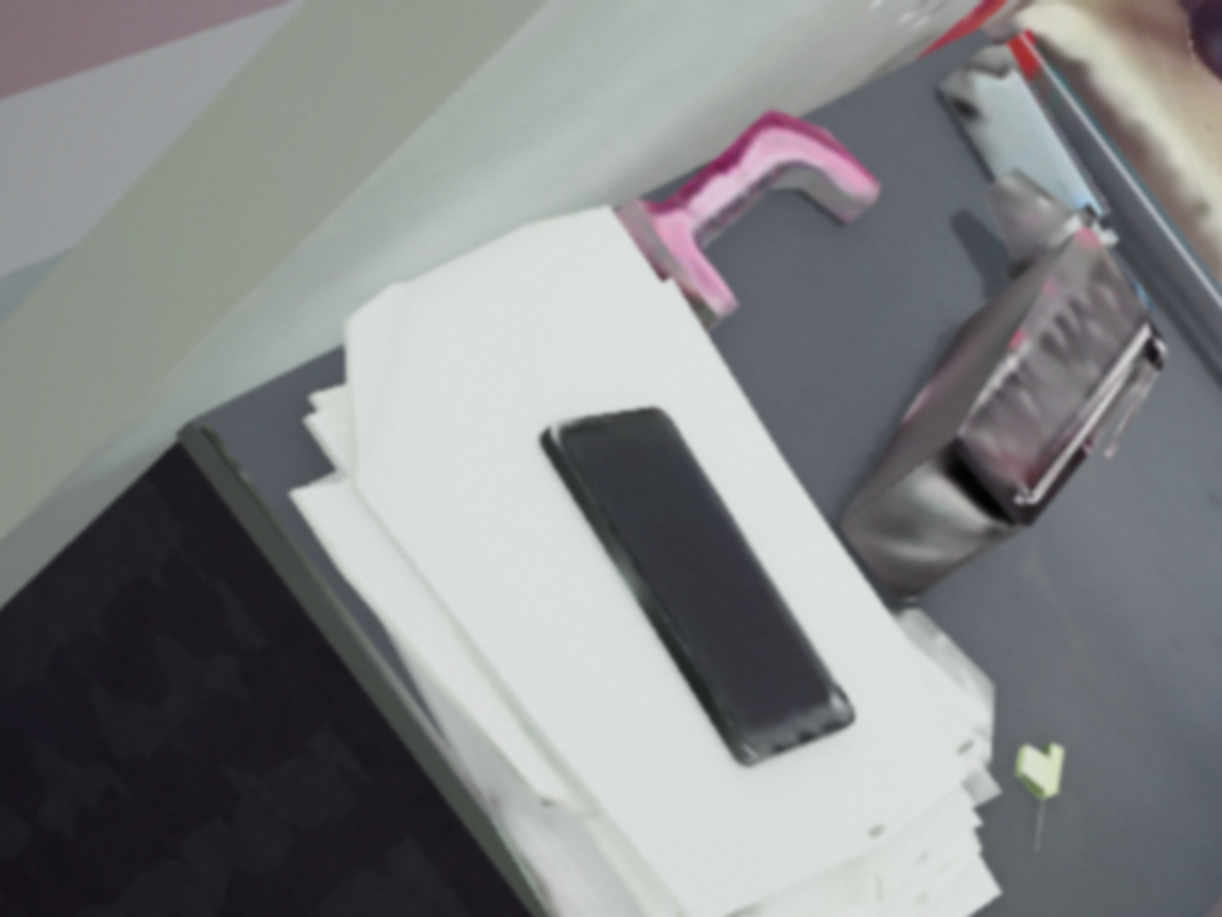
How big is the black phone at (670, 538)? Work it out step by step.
Physical size ~ 17.3 cm
Endpoints: (593, 416), (802, 746)
Apparent size = sqrt((802 - 593)**2 + (746 - 416)**2) = 391 px
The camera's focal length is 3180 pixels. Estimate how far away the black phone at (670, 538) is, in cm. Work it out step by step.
Depth = focal length * physical size / apparent size = 3180 * 17.3 / 391 = 140.7 cm
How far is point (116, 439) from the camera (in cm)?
125.4
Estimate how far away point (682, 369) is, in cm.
148.1
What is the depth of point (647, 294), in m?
1.491
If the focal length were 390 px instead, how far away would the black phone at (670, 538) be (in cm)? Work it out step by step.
Depth = focal length * physical size / apparent size = 390 * 17.3 / 391 = 17.3 cm
